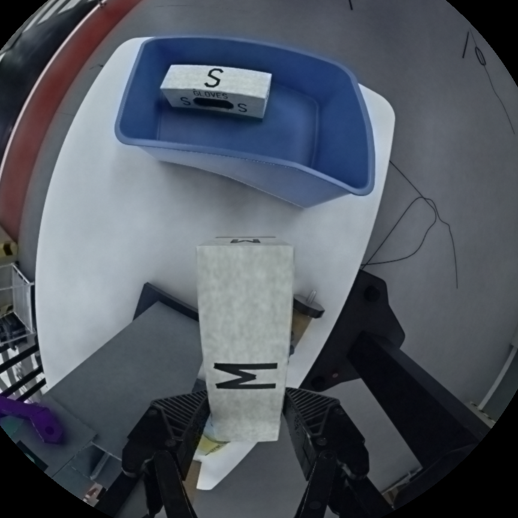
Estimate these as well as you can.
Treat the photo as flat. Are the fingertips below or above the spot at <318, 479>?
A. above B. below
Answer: A
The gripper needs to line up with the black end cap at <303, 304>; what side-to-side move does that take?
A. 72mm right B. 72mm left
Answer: A
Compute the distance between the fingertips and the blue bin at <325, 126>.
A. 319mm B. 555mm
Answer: A
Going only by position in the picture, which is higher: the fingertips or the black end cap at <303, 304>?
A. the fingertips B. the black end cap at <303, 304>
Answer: B
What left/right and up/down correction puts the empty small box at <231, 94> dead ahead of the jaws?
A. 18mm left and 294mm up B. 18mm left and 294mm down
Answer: A
